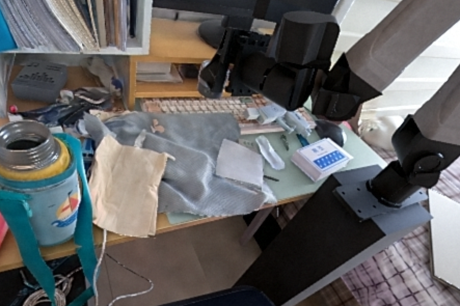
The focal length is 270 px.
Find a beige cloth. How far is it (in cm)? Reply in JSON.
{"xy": [117, 168], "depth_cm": 45.1}
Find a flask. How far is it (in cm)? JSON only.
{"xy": [45, 211], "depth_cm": 30.7}
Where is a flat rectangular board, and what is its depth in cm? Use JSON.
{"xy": [459, 231], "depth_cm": 86.7}
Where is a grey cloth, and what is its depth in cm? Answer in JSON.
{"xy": [199, 136], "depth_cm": 57.2}
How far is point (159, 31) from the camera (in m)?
0.603
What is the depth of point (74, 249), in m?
0.375
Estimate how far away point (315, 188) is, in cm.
56.1
